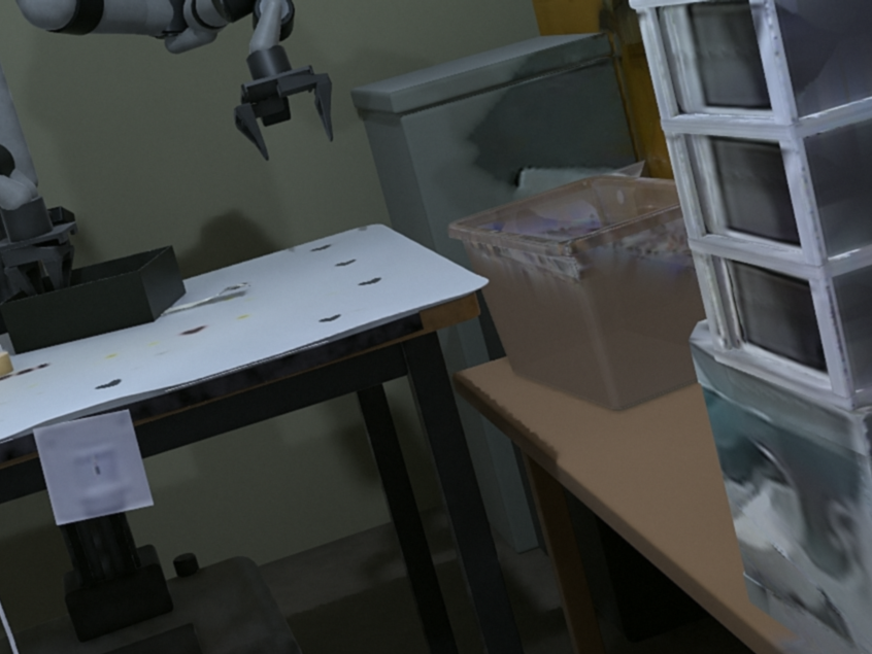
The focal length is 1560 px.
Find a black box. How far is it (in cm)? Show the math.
Pixel: (138, 290)
Edges: (5, 322), (182, 278)
Size in the image = sqrt((182 - 5)^2 + (322 - 278)^2) = 182 px
Physical size ≈ 24.3 cm
Distance = focal length * physical size / size in the image = 1560 * 24.3 / 182 = 208.3 cm
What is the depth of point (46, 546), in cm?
311.7
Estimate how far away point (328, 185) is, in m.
3.131
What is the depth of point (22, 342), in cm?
201.0
